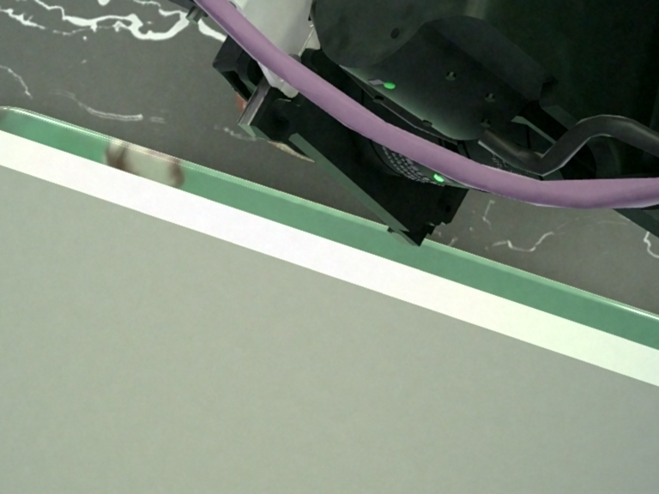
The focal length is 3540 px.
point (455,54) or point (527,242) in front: point (455,54)
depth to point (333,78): 1164 mm
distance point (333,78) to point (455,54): 112 mm
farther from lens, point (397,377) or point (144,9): point (144,9)
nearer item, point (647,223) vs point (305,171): point (647,223)
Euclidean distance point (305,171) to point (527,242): 103 mm
